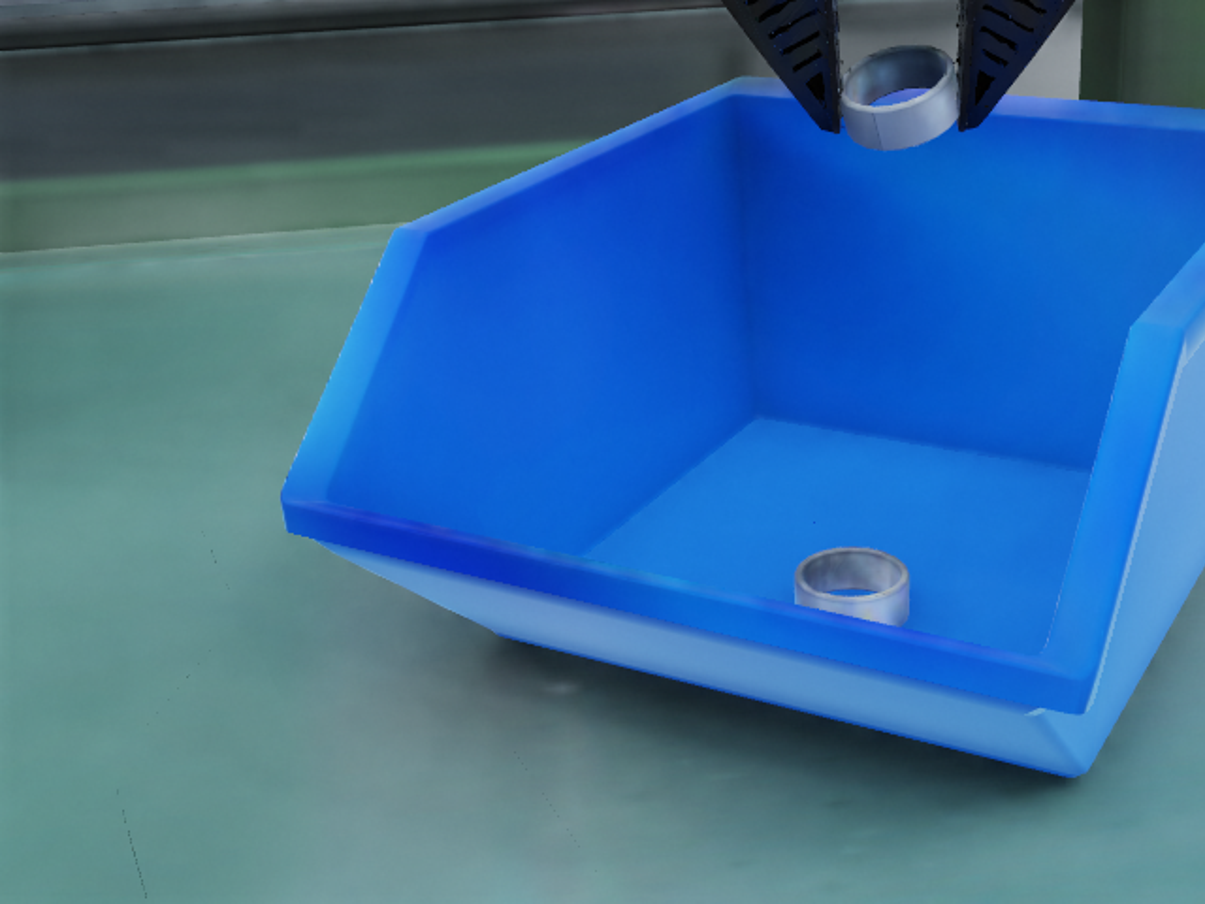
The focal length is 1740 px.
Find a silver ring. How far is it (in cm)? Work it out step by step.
Pixel: (870, 125)
Edges: (841, 112), (958, 83)
Apparent size = √((958 - 841)² + (112 - 83)²) = 121 px
True size ≈ 1.8 cm
Distance = focal length · true size / apparent size = 1740 · 1.8 / 121 = 25.9 cm
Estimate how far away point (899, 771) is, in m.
0.240
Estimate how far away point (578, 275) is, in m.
0.288
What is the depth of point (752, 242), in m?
0.337
